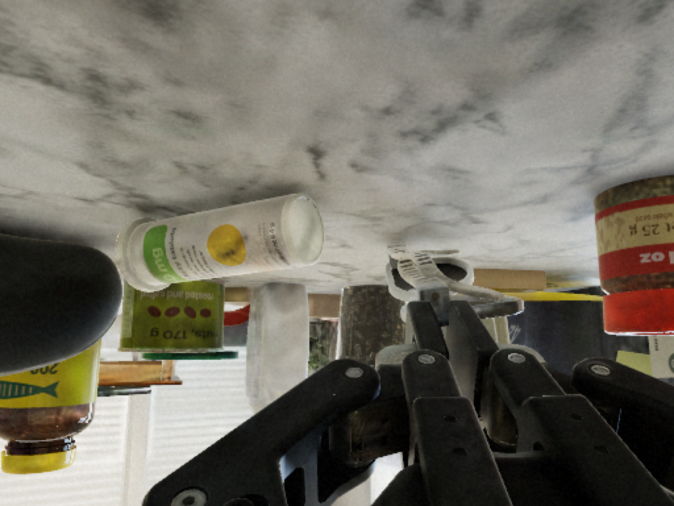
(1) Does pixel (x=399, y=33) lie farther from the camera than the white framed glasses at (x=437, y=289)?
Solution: no
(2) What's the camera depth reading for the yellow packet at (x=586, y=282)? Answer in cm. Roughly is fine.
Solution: 43 centimetres
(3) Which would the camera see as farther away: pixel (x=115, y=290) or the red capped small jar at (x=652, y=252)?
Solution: pixel (x=115, y=290)
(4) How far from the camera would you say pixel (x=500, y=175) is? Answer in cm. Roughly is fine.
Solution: 18 centimetres
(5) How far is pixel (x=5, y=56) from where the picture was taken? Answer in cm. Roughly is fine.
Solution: 11 centimetres
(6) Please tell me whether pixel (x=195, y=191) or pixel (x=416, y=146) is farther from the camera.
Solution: pixel (x=195, y=191)
